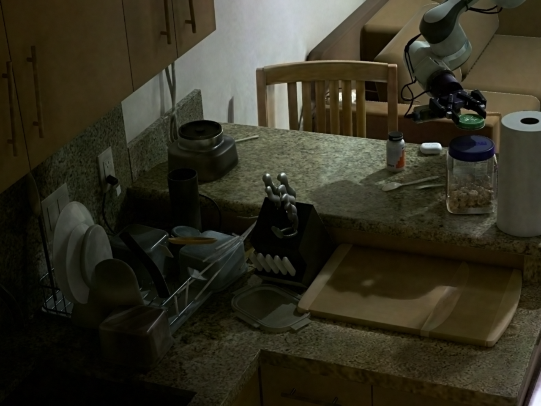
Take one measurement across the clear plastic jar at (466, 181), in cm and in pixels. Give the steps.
True span ≈ 12.9 cm
Opposite edges: (445, 181), (496, 182)
Span in pixels = √((496 - 445)² + (182 - 181)²) = 51 px
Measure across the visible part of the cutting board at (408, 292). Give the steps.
True span ≈ 49.7 cm
Opposite edges: (316, 277), (515, 310)
Span in pixels = √((515 - 316)² + (310 - 277)²) = 202 px
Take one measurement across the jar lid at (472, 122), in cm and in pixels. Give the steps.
True span ≈ 6.4 cm
Opposite edges: (459, 122), (484, 122)
Span in pixels = 484 - 459 = 25 px
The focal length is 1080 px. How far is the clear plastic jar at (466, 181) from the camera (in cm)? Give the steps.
Depth = focal length × true span / span in pixels = 1080 × 12.9 / 51 = 273.2 cm
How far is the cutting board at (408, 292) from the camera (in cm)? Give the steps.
Depth = focal length × true span / span in pixels = 1080 × 49.7 / 202 = 265.7 cm
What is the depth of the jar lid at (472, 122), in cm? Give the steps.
Depth = focal length × true span / span in pixels = 1080 × 6.4 / 25 = 276.5 cm
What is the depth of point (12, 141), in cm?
196.1
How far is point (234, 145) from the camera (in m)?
3.083
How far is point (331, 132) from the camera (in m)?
3.690
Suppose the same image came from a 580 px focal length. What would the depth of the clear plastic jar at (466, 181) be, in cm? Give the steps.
Depth = focal length × true span / span in pixels = 580 × 12.9 / 51 = 146.7 cm
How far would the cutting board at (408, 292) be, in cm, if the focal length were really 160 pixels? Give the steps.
Depth = focal length × true span / span in pixels = 160 × 49.7 / 202 = 39.4 cm
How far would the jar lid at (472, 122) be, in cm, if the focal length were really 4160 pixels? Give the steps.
Depth = focal length × true span / span in pixels = 4160 × 6.4 / 25 = 1065.0 cm
